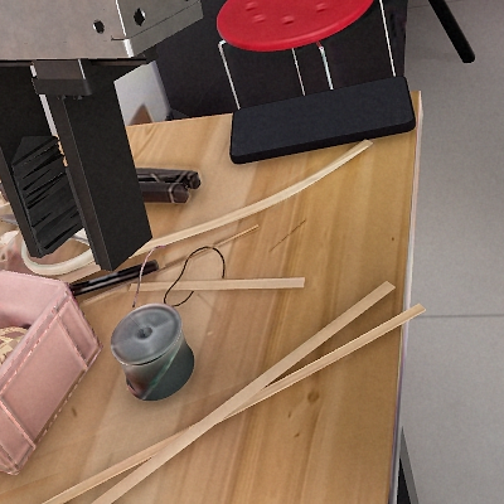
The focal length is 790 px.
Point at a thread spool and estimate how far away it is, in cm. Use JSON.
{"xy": [164, 347], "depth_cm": 48.5}
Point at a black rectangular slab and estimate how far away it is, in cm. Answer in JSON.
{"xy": [310, 115], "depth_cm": 67.9}
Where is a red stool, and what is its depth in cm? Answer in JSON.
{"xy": [232, 22], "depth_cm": 155.4}
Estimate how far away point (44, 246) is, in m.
0.345
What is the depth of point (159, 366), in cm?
48.6
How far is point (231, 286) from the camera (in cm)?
56.2
